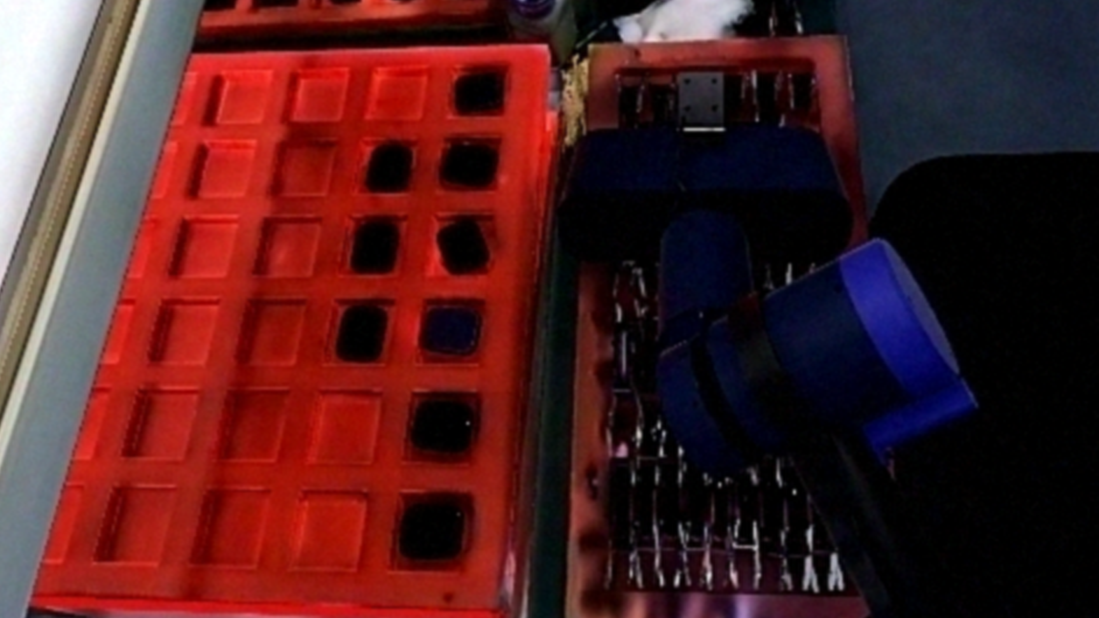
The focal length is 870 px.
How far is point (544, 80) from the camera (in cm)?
72.5
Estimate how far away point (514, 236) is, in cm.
66.5
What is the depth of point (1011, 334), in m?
1.043
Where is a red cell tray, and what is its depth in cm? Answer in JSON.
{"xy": [197, 476], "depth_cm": 60.9}
